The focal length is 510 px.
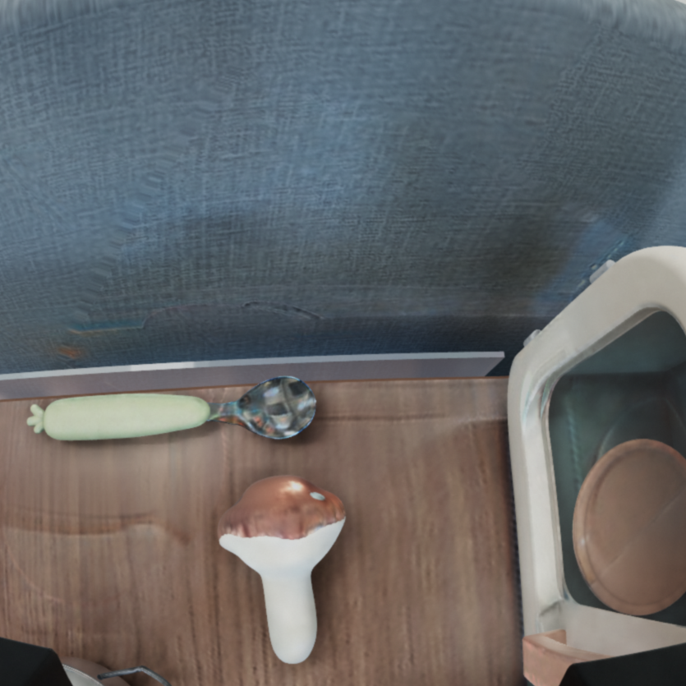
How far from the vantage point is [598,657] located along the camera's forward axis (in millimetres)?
128

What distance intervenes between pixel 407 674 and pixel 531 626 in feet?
0.209

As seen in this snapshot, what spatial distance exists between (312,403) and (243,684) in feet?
0.456

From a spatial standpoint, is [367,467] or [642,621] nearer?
[642,621]

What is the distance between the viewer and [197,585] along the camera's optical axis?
0.214 meters

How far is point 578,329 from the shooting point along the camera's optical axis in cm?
17.6

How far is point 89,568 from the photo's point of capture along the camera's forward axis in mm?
211

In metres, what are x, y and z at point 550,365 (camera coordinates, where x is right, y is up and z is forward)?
(0.085, -0.008, 0.200)

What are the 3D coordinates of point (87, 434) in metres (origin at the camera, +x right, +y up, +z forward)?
(-0.123, -0.041, 0.223)

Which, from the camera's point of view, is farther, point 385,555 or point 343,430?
point 343,430

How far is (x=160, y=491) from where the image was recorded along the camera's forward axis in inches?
8.98

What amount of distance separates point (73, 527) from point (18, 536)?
0.113ft

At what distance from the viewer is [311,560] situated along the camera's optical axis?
0.623 feet

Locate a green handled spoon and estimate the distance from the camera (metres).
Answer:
(95,419), 0.223 metres

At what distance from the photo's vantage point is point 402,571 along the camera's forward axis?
0.731 ft

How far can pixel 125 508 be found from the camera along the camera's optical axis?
0.224 metres

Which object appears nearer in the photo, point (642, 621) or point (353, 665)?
point (642, 621)

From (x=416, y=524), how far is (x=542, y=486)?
6.3 cm
